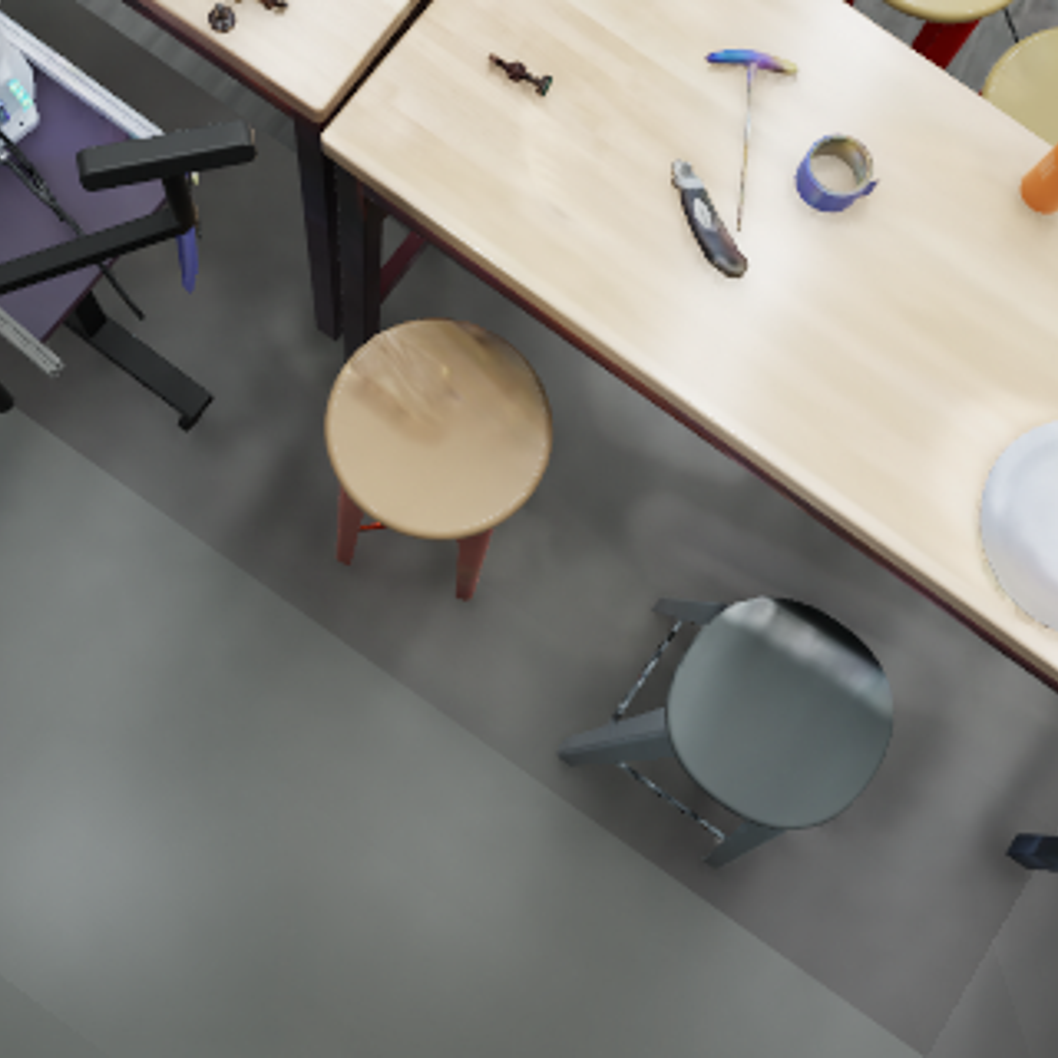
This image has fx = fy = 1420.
Say the depth of the stool at pixel [457, 438]. Answer in a sentence.
=> It's roughly 2.09m from the lens.
The blue tape roll: how wide? Tell me briefly.
=> Something like 0.10m.
